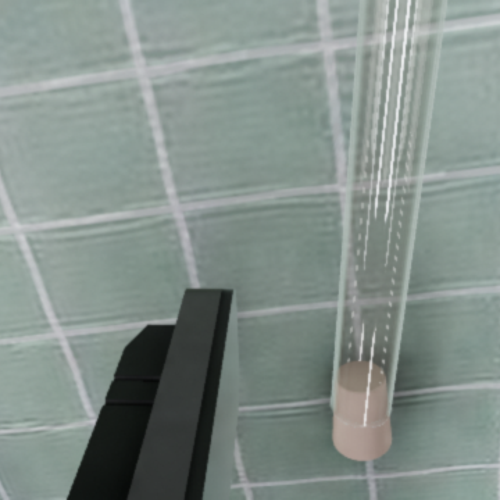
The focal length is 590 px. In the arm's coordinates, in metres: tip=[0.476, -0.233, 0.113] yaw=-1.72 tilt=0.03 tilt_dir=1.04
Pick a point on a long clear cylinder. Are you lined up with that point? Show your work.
Long clear cylinder: at (397, 114)
Where the gripper would land: (353, 178)
Gap right in the image: about 0.008 m
Gap up in the image: about 0.017 m
Image right, in the arm's axes = (cos(yaw), sin(yaw)) = (cos(-1.72), sin(-1.72)) = (-0.149, -0.989)
Image up, in the arm's axes = (-sin(yaw), cos(yaw)) = (0.989, -0.149)
Move = gap right * image right + gap up * image up = 0.008 * (-0.149, -0.989) + 0.017 * (0.989, -0.149) = (0.016, -0.010) m
Goal = tip + move = (0.476, -0.233) + (0.016, -0.010) = (0.492, -0.243) m
Distance to move = sqrt(0.016^2 + (-0.010)^2) = 0.019 m
Lined up (within 0.02 m)? 0.019 < 0.02, so yes
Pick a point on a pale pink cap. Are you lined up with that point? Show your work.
Pale pink cap: at (353, 443)
Where the gripper would land: (353, 178)
Gap right in the image: about 0.005 m
Gap up in the image: about -0.087 m
Image right, in the arm's axes = (cos(yaw), sin(yaw)) = (cos(-1.72), sin(-1.72)) = (-0.149, -0.989)
Image up, in the arm's axes = (-sin(yaw), cos(yaw)) = (0.989, -0.149)
Move = gap right * image right + gap up * image up = 0.005 * (-0.149, -0.989) + (-0.087) * (0.989, -0.149) = (-0.087, 0.008) m
Goal = tip + move = (0.476, -0.233) + (-0.087, 0.008) = (0.389, -0.225) m
Distance to move = sqrt((-0.087)^2 + 0.008^2) = 0.087 m
Lined up (within 0.02 m)? 0.087 >= 0.02, so no
